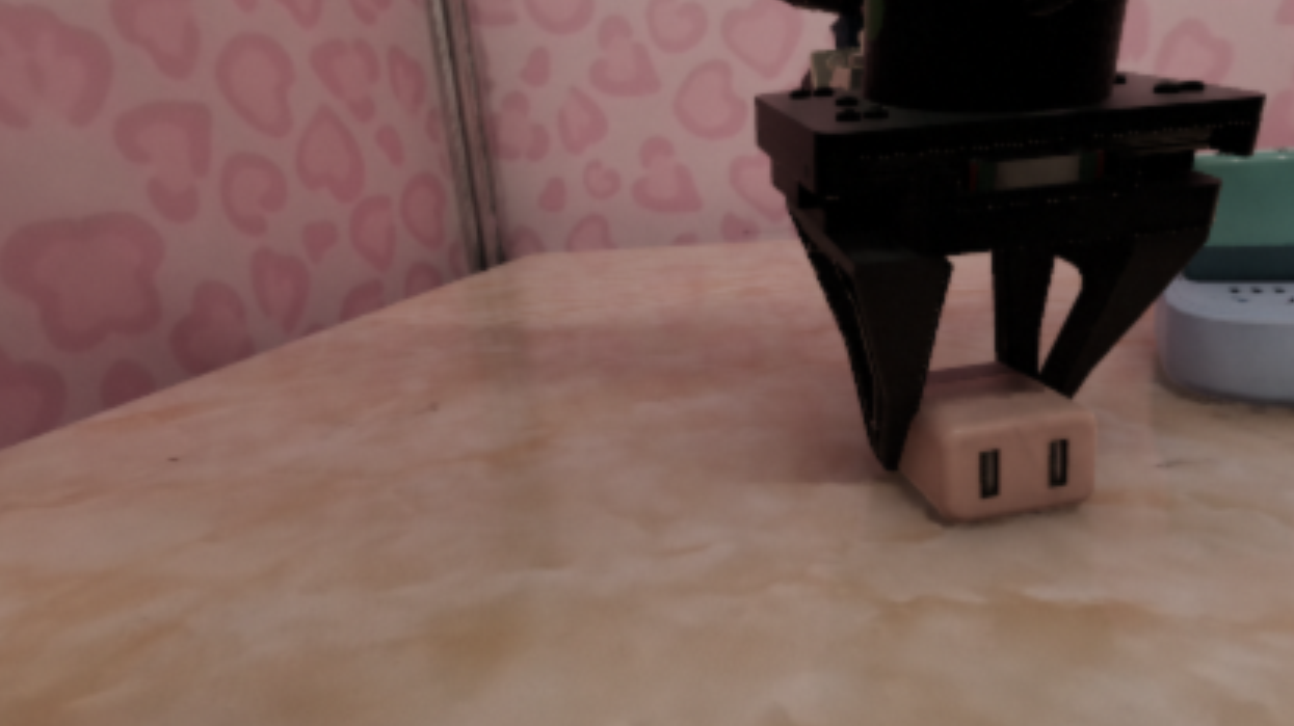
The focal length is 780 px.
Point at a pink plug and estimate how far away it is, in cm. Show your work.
Location: (1005, 468)
Endpoints: (901, 453), (1096, 425)
Span in pixels = √((1096 - 901)² + (453 - 425)²) = 197 px
Actual span ≈ 4.8 cm
Distance = focal length · actual span / span in pixels = 780 · 4.8 / 197 = 19.0 cm
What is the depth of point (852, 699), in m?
0.140
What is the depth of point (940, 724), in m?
0.132
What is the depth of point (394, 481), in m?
0.252
